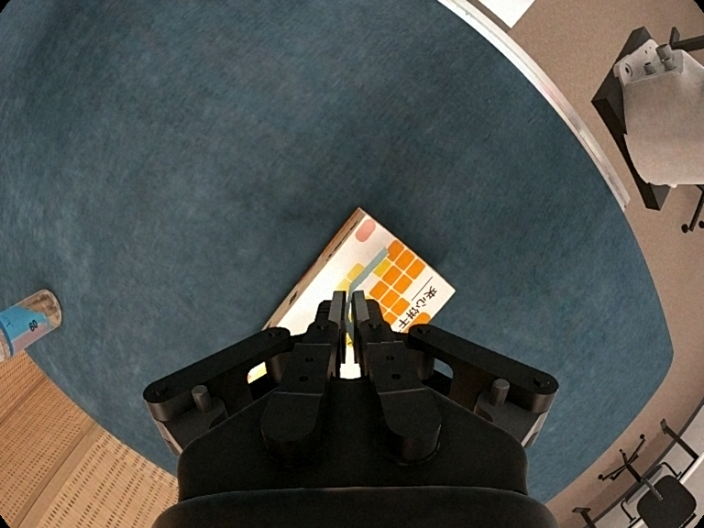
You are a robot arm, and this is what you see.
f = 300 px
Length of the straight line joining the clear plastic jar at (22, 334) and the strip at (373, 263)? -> 389 millimetres or so.
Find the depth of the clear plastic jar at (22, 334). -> The depth is 178 millimetres.
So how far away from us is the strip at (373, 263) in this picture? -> Looks like 144 millimetres.
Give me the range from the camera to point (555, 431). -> It's 339 millimetres away.
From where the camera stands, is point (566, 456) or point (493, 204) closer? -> Point (493, 204), it seems.
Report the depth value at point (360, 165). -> Somewhere near 232 millimetres.
